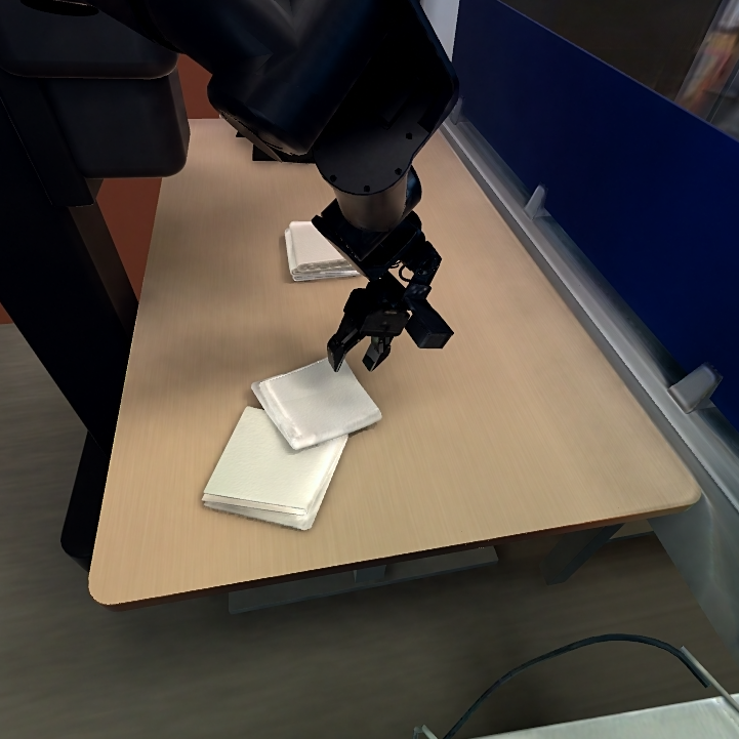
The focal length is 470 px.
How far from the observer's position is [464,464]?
28.42 inches

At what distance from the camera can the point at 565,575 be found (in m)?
1.272

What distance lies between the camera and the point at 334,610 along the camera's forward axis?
4.105ft

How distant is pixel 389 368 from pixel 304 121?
0.569 m

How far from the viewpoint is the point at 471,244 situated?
3.775 ft

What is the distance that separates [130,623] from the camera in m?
1.207

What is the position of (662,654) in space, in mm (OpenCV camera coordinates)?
(770, 749, 1214)

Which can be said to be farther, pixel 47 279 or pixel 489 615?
pixel 489 615

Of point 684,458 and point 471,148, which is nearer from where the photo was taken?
point 684,458

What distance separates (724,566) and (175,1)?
0.911m

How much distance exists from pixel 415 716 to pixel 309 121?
50.11 inches

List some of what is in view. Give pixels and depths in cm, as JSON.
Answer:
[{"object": "folded white towel", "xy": [320, 392], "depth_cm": 77.7}]

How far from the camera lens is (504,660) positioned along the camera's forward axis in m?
1.188

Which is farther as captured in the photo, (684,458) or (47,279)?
(47,279)

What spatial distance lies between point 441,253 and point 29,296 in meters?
0.836

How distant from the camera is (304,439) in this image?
0.688 metres

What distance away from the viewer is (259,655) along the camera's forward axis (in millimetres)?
1171

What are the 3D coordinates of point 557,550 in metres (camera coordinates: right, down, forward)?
(0.503, 0.487, 1.246)
